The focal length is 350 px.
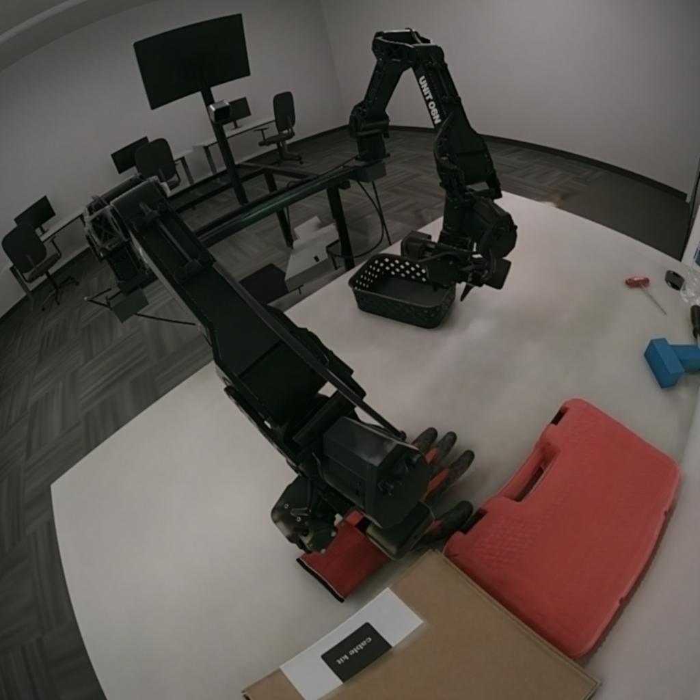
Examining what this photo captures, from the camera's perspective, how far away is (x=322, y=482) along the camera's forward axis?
0.289 metres

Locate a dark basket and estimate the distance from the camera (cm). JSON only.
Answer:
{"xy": [420, 308], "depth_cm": 59.4}

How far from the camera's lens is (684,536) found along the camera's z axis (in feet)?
0.668

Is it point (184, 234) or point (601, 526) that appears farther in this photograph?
point (601, 526)

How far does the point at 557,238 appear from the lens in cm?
77.8

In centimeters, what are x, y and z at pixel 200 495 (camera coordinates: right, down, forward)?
(-23.1, 22.6, 47.0)

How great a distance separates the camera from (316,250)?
2.877 feet

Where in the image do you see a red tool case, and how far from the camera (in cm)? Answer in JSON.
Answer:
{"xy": [575, 565], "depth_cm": 25.6}

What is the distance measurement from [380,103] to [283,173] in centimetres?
49.4

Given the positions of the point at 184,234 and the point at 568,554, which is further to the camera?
the point at 568,554

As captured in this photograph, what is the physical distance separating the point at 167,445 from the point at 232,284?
47.8 cm

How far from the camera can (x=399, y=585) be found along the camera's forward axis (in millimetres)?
256

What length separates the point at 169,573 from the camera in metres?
0.382

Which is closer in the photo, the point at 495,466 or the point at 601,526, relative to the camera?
the point at 601,526

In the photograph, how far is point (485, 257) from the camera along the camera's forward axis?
1.420ft

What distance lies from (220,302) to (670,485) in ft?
1.711

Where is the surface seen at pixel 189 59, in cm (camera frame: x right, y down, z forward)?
(-35.4, -64.2, 51.6)

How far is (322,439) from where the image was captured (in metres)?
0.232

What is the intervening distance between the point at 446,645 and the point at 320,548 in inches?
5.67

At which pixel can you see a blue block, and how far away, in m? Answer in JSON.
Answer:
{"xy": [665, 362], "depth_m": 0.415}
